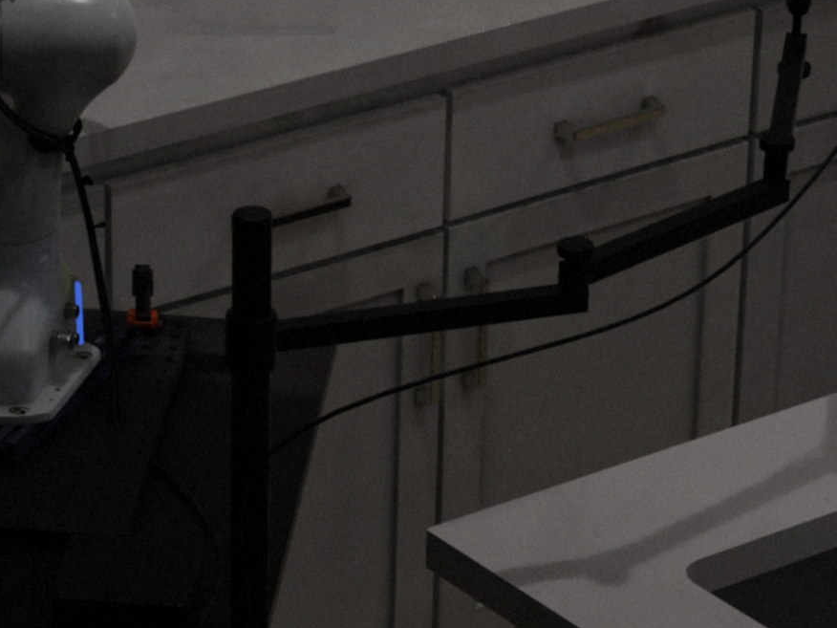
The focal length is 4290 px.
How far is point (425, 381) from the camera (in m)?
3.63
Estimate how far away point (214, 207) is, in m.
4.71
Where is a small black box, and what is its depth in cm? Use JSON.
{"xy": [120, 578], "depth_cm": 378.9}
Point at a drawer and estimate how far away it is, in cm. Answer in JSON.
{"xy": [698, 82], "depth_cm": 507.8}
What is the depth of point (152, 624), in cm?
375.8
